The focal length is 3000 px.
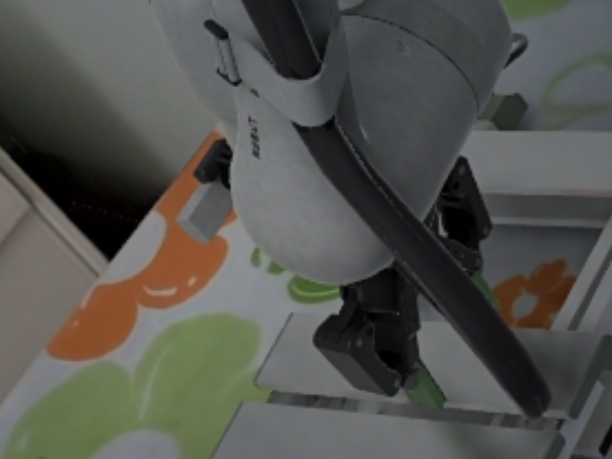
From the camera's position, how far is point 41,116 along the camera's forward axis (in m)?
3.002

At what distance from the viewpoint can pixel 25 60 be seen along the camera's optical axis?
2882mm

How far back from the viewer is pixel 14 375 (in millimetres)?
2723

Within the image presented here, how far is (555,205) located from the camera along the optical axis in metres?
1.846

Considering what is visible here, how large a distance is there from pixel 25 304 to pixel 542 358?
1.083 m

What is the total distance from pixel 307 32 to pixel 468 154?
56.0 centimetres

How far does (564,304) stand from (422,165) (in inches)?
12.93

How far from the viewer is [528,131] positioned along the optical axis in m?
1.856

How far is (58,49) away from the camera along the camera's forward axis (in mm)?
2791

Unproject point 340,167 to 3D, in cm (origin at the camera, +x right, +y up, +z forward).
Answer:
(1.6, 2.8, 137.0)

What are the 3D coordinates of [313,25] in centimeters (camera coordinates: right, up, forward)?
(0.4, 9.2, 135.1)

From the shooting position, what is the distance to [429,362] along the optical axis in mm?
1761

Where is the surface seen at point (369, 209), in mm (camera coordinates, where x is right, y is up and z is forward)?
(29, 9, 1381)

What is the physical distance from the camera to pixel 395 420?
68.72 inches

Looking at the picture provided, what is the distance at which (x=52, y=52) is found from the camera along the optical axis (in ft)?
9.215
